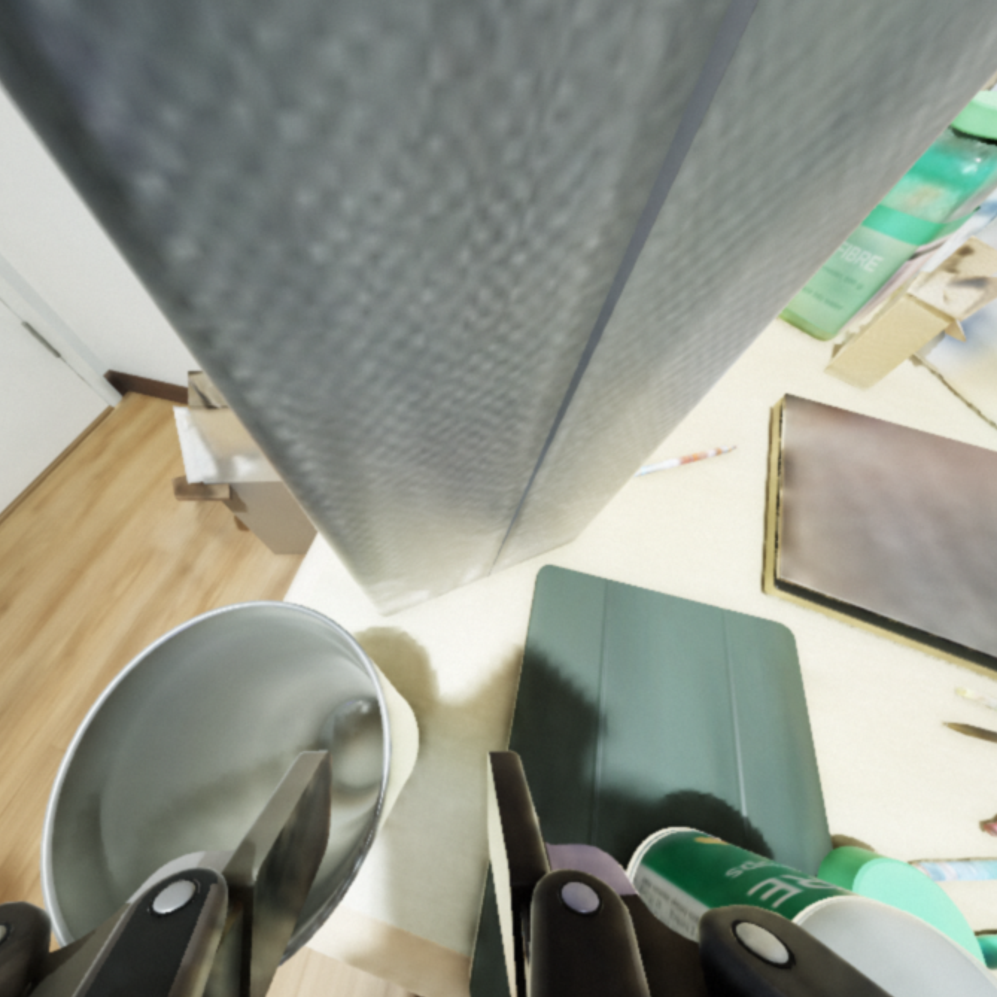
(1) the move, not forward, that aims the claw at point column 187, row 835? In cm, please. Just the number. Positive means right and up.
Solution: [-7.1, -2.9]
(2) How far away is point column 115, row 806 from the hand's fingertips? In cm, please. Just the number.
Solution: 8.0
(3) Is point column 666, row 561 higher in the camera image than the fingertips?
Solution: yes
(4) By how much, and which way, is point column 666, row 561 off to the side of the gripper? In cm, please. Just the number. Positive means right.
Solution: 19.9
